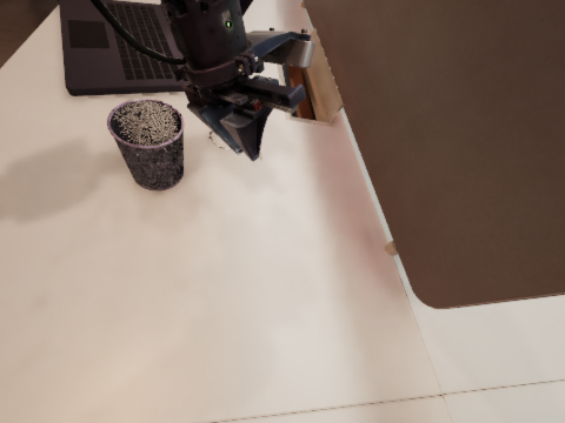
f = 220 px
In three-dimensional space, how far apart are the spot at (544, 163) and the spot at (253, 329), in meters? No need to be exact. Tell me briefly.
Just about 0.35 metres.
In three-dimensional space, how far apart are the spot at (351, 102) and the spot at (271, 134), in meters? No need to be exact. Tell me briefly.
Just about 0.21 metres.
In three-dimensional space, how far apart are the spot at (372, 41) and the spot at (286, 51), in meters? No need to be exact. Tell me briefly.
Just about 0.36 metres.
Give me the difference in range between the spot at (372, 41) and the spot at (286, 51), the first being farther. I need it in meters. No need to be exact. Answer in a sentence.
The spot at (372, 41) sits 0.26 metres further back.
